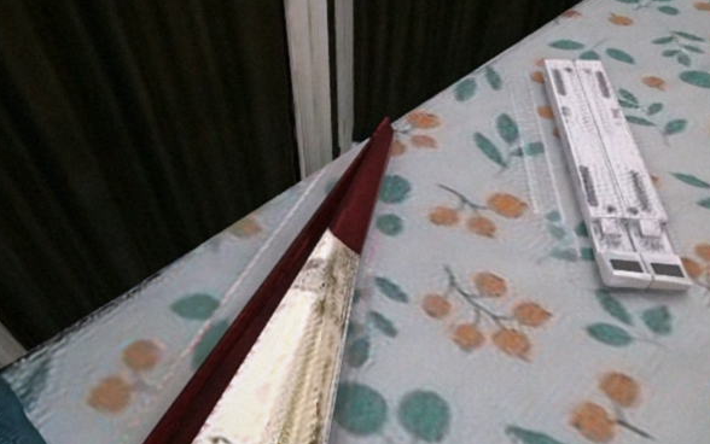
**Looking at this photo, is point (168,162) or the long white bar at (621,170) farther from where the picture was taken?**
point (168,162)

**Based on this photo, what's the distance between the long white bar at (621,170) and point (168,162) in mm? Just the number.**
501

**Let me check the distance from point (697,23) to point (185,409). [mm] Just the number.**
670

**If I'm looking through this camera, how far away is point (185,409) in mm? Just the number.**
285

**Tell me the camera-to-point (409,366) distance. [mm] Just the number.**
316

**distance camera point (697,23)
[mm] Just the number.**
617

